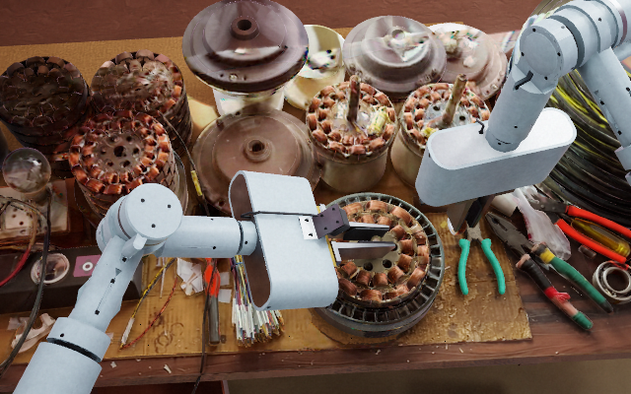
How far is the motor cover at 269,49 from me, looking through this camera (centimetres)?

86.2

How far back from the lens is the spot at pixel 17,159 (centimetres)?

77.5

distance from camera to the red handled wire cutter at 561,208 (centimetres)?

91.9

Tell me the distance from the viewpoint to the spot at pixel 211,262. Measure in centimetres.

86.6

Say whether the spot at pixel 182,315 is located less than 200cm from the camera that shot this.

yes

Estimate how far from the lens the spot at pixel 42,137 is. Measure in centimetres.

84.2

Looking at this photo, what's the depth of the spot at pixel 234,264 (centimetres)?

87.2

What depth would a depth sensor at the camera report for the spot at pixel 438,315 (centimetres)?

85.7

